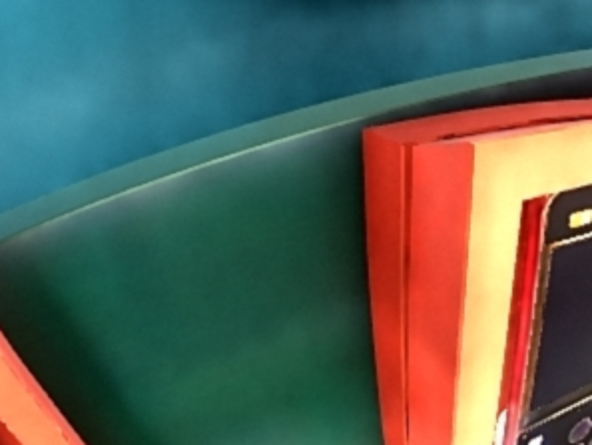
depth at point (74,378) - 0.198 m.
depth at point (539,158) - 0.160 m.
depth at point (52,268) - 0.182 m.
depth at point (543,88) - 0.224 m.
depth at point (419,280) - 0.193 m.
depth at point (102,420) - 0.207 m.
